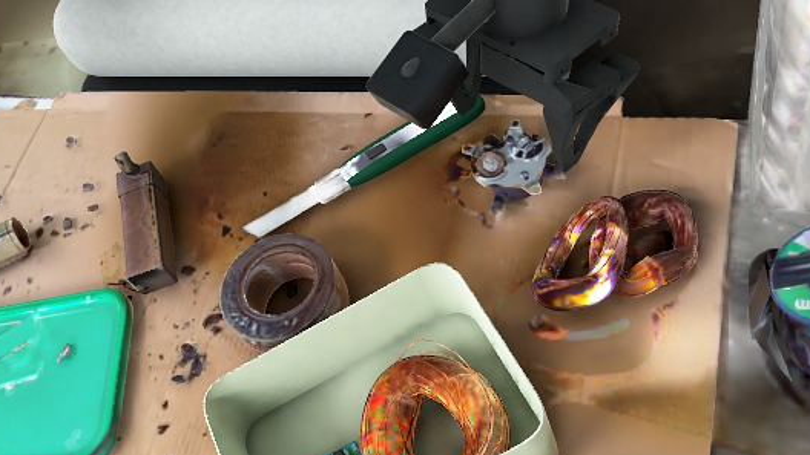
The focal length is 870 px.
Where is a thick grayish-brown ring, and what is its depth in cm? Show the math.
Location: (272, 271)
Opposite edges: (224, 317), (331, 258)
Apparent span = √((331 - 224)² + (317 - 258)²) = 122 px
Real span ≈ 8.4 cm
Depth = focal length × real span / apparent span = 870 × 8.4 / 122 = 59.9 cm
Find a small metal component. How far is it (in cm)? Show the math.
Location: (523, 161)
Opposite edges: (478, 182), (548, 142)
Apparent span = √((548 - 478)² + (182 - 142)²) = 81 px
Real span ≈ 5.9 cm
Depth = focal length × real span / apparent span = 870 × 5.9 / 81 = 63.4 cm
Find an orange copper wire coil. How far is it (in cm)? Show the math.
Location: (382, 429)
Opposite edges: (360, 450), (488, 381)
Apparent span = √((488 - 360)² + (450 - 381)²) = 145 px
Real span ≈ 8.9 cm
Depth = focal length × real span / apparent span = 870 × 8.9 / 145 = 53.4 cm
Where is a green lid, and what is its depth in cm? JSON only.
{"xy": [74, 429], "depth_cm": 63.1}
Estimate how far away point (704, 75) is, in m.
0.80
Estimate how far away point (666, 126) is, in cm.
62.1
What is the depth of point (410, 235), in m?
0.64
